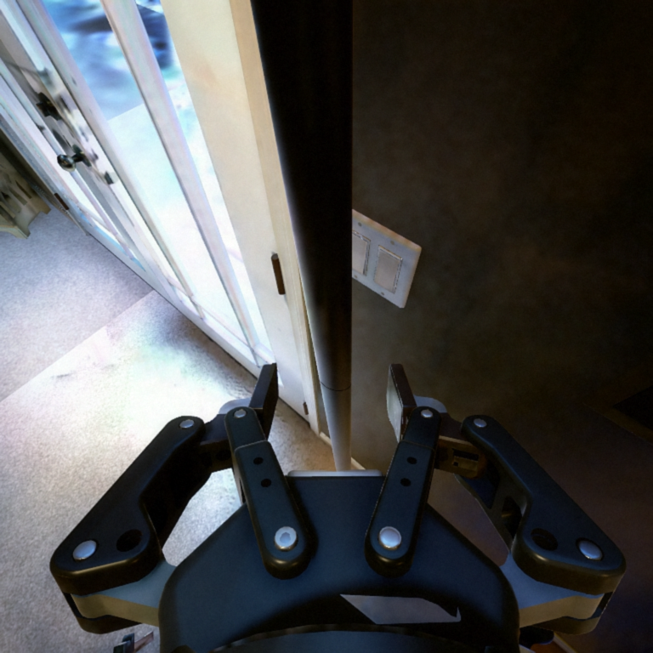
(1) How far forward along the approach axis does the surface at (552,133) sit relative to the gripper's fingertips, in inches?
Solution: Approx. 4.3 inches
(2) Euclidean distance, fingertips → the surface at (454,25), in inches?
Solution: Approx. 9.4 inches
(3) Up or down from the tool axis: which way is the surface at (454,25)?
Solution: Up
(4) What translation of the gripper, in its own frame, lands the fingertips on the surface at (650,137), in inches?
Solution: Right: 7.2 inches, up: 4.5 inches and forward: 2.9 inches
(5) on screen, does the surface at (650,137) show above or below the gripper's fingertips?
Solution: Above
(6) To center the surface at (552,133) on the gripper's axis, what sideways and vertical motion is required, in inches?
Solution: Right: 5.8 inches and up: 4.6 inches
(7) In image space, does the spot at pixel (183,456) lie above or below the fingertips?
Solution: Below
